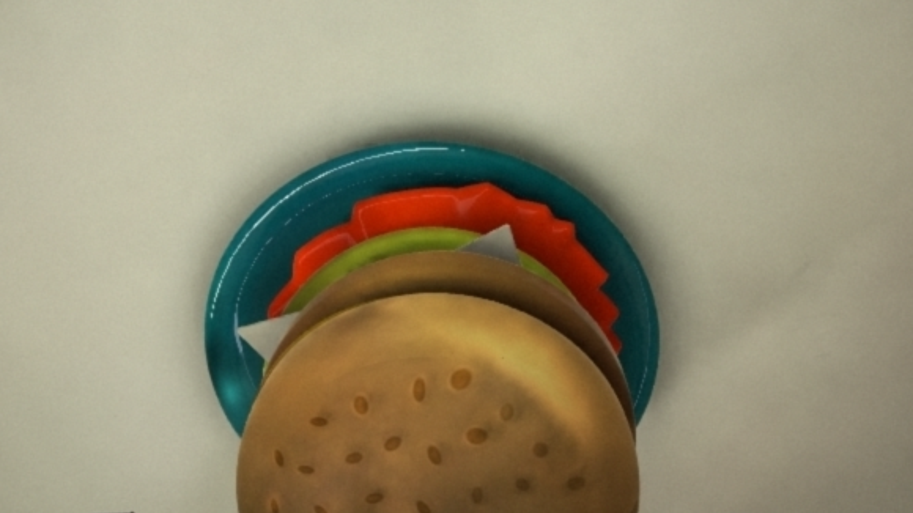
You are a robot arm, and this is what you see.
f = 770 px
Query: Is pixel (863, 143) to the gripper's left or to its right? Reply in plain English.
Result: Right, I think.
Query: In the wrist image, what vertical offset does pixel (863, 143) have from the end effector's pointing axis (cm)? Reply in plain English.
Result: 4.1 cm up in the wrist view.
Query: Does the TCP fall short of pixel (863, 143) after 14 cm along its heading?
Result: no
